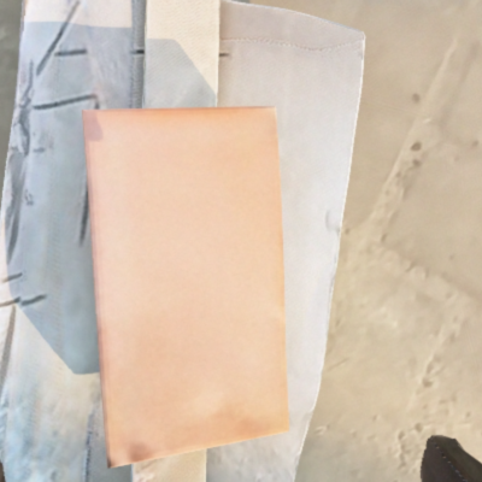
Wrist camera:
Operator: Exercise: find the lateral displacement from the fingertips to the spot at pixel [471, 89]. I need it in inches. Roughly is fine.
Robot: Right by 9 inches
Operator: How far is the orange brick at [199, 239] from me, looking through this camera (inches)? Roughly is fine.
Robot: 7 inches
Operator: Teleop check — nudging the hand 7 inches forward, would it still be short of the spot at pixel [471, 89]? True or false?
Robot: True
